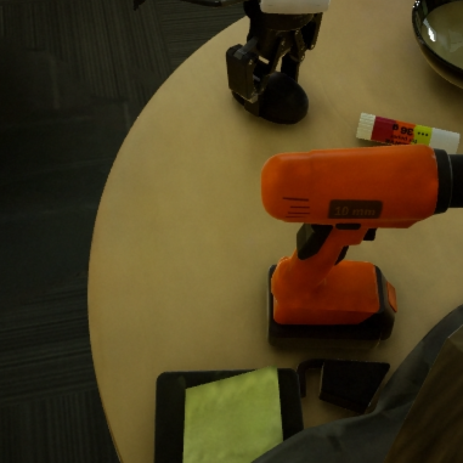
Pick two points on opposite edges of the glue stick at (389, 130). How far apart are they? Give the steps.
Actual size ≈ 8.2 cm
Edges: (358, 124), (430, 140)
Apparent size = sqrt((430 - 358)^2 + (140 - 124)^2) = 74 px
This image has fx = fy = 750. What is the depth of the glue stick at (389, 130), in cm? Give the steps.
Distance = focal length * actual size / apparent size = 750 * 8.2 / 74 = 83.1 cm
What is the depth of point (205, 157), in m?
0.821
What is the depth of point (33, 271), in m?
1.565
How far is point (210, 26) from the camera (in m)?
2.109
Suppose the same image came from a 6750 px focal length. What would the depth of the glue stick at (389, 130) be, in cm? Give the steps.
Distance = focal length * actual size / apparent size = 6750 * 8.2 / 74 = 748.0 cm
